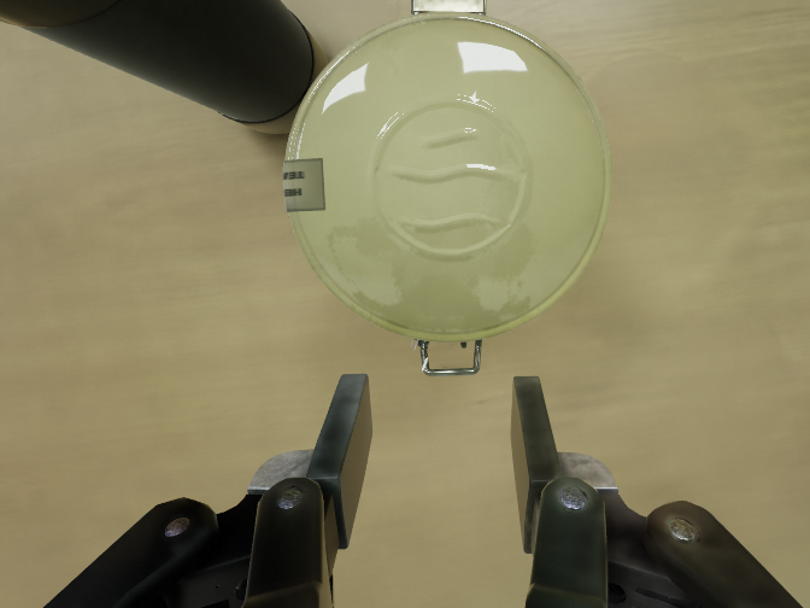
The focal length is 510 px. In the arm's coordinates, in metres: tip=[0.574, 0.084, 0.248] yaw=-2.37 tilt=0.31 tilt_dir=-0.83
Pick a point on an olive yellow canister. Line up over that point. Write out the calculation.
Olive yellow canister: at (461, 204)
Where the gripper would land: (448, 298)
Offset right in the picture ≈ 0.006 m
Offset up in the picture ≈ 0.055 m
Picture right, in the arm's axes = (cos(yaw), sin(yaw)) = (cos(-2.37), sin(-2.37)) = (-0.717, -0.697)
Picture up, in the arm's axes = (-sin(yaw), cos(yaw)) = (0.697, -0.717)
Move = offset right * picture right + offset up * picture up = 0.006 * (-0.717, -0.697) + 0.055 * (0.697, -0.717) = (0.034, -0.044) m
New position = tip + move = (0.574, 0.084) + (0.034, -0.044) = (0.608, 0.040) m
Length of the move = sqrt(0.034^2 + (-0.044)^2) = 0.056 m
Lined up to begin with (within 0.02 m)? 0.056 >= 0.02, so no
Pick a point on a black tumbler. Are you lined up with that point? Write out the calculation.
Black tumbler: at (188, 21)
Where the gripper would land: (448, 298)
Offset right in the picture ≈ -0.078 m
Offset up in the picture ≈ 0.112 m
Picture right, in the arm's axes = (cos(yaw), sin(yaw)) = (cos(-2.37), sin(-2.37)) = (-0.717, -0.697)
Picture up, in the arm's axes = (-sin(yaw), cos(yaw)) = (0.697, -0.717)
Move = offset right * picture right + offset up * picture up = -0.078 * (-0.717, -0.697) + 0.112 * (0.697, -0.717) = (0.134, -0.026) m
New position = tip + move = (0.574, 0.084) + (0.134, -0.026) = (0.708, 0.058) m
Length of the move = sqrt(0.134^2 + (-0.026)^2) = 0.136 m
Lined up (within 0.02 m)? 0.136 >= 0.02, so no
